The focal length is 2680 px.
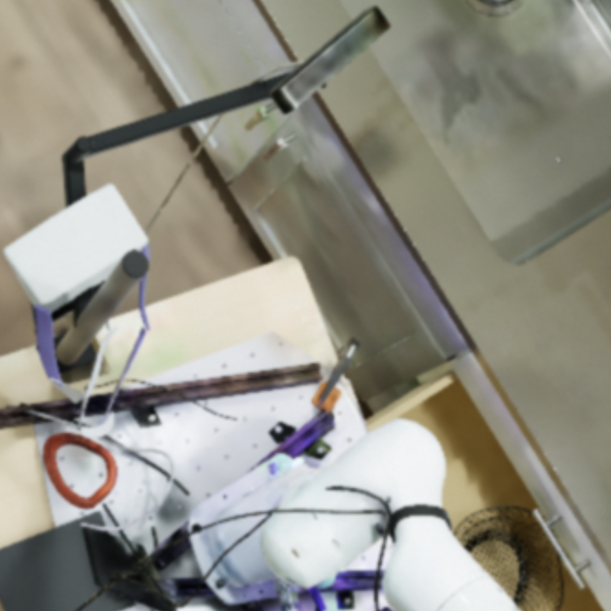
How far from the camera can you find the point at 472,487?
13.591 ft

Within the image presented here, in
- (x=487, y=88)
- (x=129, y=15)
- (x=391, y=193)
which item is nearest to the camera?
(x=391, y=193)

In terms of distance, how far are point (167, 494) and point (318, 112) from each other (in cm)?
59.6

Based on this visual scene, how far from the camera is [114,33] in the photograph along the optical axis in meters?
4.583

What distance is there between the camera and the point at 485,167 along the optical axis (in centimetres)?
394.7

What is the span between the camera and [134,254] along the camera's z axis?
2918mm

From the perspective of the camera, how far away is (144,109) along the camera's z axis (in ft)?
15.009

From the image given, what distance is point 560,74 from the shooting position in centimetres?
398.8

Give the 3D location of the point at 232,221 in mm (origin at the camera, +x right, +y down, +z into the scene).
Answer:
(-125, -144, 4577)

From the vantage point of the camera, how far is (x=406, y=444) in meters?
3.227

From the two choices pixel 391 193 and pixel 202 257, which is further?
pixel 202 257

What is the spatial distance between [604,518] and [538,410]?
0.173 meters

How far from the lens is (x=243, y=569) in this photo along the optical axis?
3484mm

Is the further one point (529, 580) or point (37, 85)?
point (37, 85)

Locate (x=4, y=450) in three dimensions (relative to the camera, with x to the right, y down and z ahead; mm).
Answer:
(-399, 192, 3558)

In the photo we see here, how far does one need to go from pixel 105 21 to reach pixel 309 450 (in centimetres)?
123.1

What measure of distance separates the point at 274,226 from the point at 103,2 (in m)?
0.531

